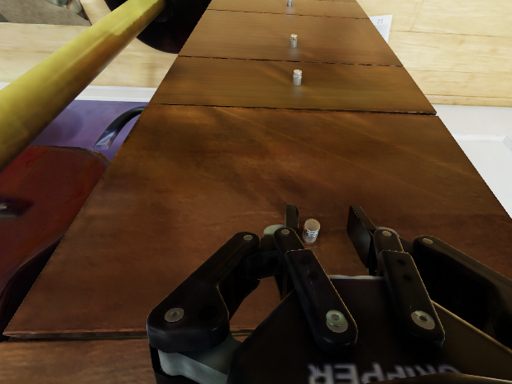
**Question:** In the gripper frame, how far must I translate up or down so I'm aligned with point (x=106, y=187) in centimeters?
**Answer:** Up by 1.1 centimetres.

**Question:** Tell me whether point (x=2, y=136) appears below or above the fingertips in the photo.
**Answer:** Above.

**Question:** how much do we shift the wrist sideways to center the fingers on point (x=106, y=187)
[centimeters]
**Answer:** Left by 17.1 centimetres.

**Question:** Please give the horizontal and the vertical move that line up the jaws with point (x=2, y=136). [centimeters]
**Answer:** Left by 38.8 centimetres, up by 3.7 centimetres.

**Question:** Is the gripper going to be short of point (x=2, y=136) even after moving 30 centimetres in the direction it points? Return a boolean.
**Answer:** False

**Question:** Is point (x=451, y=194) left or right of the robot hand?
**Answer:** Right.

